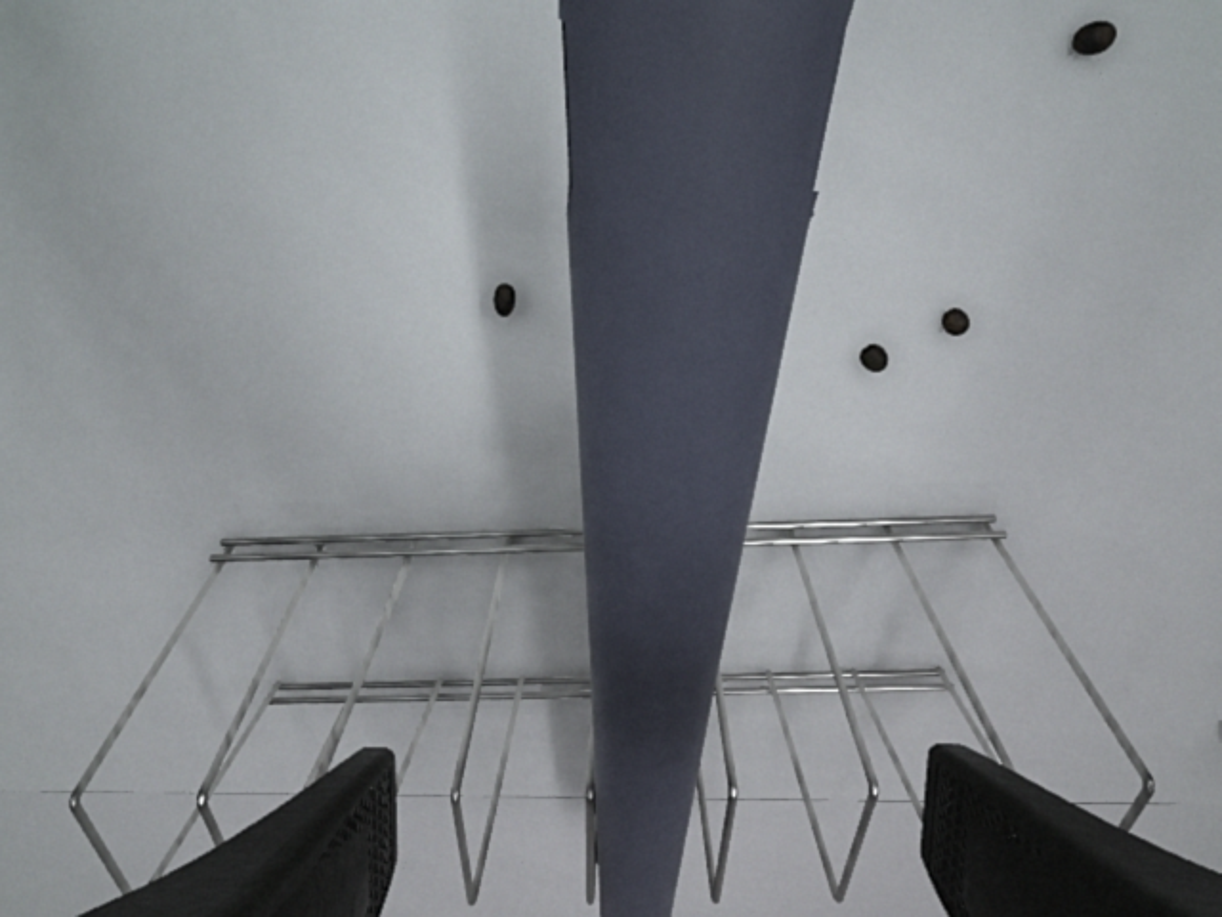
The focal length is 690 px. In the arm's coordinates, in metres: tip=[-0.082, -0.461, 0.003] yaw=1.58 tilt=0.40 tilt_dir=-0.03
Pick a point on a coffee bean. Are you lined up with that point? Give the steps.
Coffee bean: pixel (1083, 39)
Where the gripper would land: (656, 711)
Error right in the image ≈ 0.113 m
Error up in the image ≈ 0.116 m
Image right, in the arm's axes = (cos(yaw), sin(yaw)) = (cos(1.58), sin(1.58)) = (-0.009, 1.000)
Image up, in the arm's axes = (-sin(yaw), cos(yaw)) = (-1.000, -0.009)
Move = error right * image right + error up * image up = 0.113 * (-0.009, 1.000) + 0.116 * (-1.000, -0.009) = (-0.117, 0.112) m
Target = tip + move = (-0.082, -0.461) + (-0.117, 0.112) = (-0.199, -0.349) m
Distance to move = sqrt((-0.117)^2 + 0.112^2) = 0.162 m
Lined up (within 0.02 m)? 0.162 >= 0.02, so no
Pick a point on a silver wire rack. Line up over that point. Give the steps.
Silver wire rack: pixel (417, 551)
Where the gripper would land: (656, 711)
Error right in the image ≈ -0.083 m
Error up in the image ≈ -0.051 m (measured in the arm's xy plane; from this camera angle, the point appears above the landing spot)
Image right, in the arm's axes = (cos(yaw), sin(yaw)) = (cos(1.58), sin(1.58)) = (-0.009, 1.000)
Image up, in the arm's axes = (-sin(yaw), cos(yaw)) = (-1.000, -0.009)
Move = error right * image right + error up * image up = -0.083 * (-0.009, 1.000) + (-0.051) * (-1.000, -0.009) = (0.052, -0.083) m
Target = tip + move = (-0.082, -0.461) + (0.052, -0.083) = (-0.030, -0.544) m
Distance to move = sqrt(0.052^2 + (-0.083)^2) = 0.098 m
Already lined up (within 0.02 m)? 0.098 >= 0.02, so no
